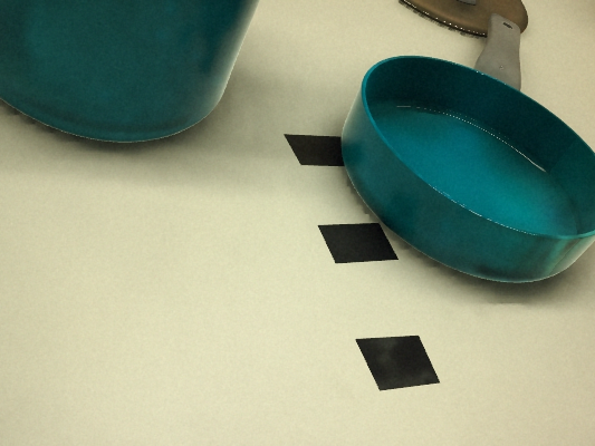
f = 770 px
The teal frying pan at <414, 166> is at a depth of 32.0 centimetres.
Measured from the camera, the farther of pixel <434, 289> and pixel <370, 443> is pixel <434, 289>.
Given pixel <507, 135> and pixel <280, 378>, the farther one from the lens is pixel <507, 135>.
